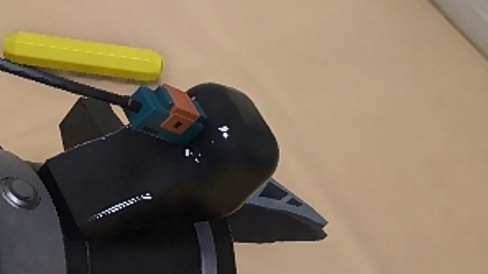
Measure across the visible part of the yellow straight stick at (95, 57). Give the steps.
Physical size ≈ 8.6 cm
Opposite edges: (3, 45), (162, 67)
Size in pixels = √((162 - 3)² + (67 - 45)²) = 161 px
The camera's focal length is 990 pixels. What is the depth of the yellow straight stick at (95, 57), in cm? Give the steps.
Depth = focal length · physical size / size in pixels = 990 · 8.6 / 161 = 52.9 cm
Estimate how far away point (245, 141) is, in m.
0.284
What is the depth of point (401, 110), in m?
0.590
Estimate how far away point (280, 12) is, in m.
0.617
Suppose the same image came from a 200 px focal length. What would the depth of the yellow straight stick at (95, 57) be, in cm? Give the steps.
Depth = focal length · physical size / size in pixels = 200 · 8.6 / 161 = 10.7 cm
